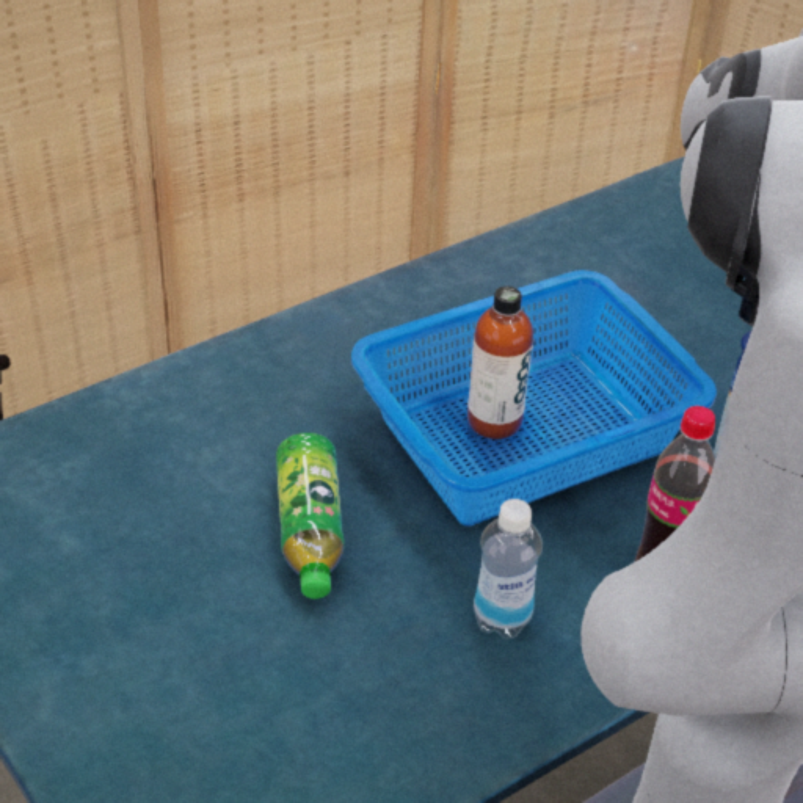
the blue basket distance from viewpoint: 1.48 meters
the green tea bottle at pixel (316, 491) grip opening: 0.06 meters
